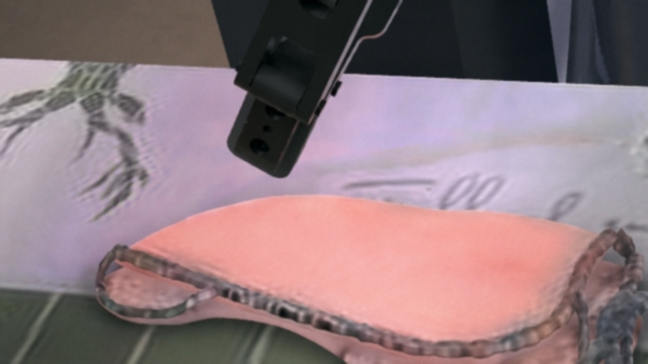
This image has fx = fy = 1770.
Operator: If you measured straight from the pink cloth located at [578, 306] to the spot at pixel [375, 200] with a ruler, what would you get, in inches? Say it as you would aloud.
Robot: four inches
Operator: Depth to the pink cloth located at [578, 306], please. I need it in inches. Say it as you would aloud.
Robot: twenty-four inches
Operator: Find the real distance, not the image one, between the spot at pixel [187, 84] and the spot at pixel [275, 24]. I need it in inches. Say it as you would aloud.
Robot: thirteen inches
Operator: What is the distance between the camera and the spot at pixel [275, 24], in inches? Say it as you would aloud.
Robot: nineteen inches
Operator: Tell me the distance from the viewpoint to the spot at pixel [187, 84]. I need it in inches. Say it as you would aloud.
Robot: thirty-two inches
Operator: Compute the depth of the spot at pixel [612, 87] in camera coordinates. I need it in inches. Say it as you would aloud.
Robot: twenty-nine inches
